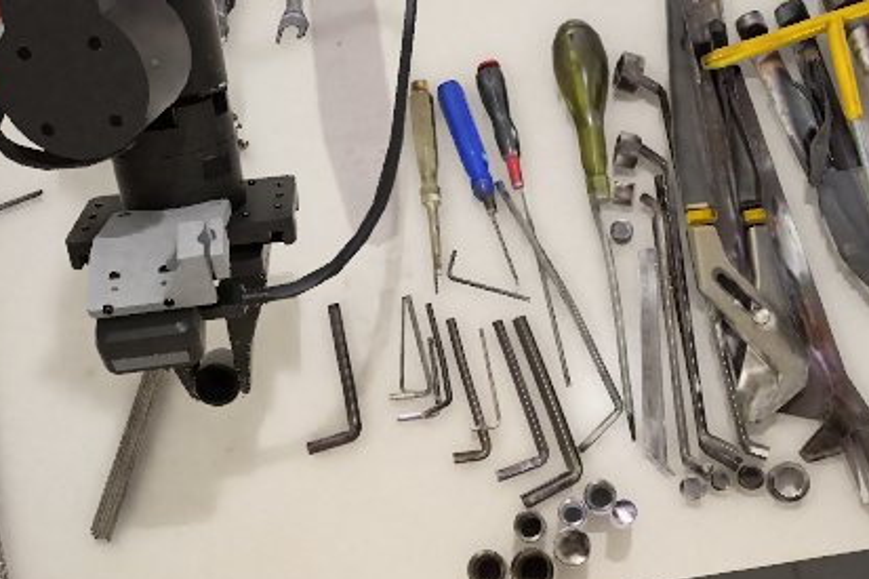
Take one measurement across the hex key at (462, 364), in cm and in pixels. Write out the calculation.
Physical size ≈ 6.6 cm
Endpoints: (449, 318), (480, 425)
Size in pixels = sqrt((480 - 449)^2 + (425 - 318)^2) = 111 px
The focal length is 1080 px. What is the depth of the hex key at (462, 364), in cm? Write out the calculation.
Depth = focal length * physical size / size in pixels = 1080 * 6.6 / 111 = 64.2 cm
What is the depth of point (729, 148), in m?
0.642
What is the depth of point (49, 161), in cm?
44.0
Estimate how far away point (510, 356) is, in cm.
63.1
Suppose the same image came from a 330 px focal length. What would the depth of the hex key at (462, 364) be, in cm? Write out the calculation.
Depth = focal length * physical size / size in pixels = 330 * 6.6 / 111 = 19.6 cm
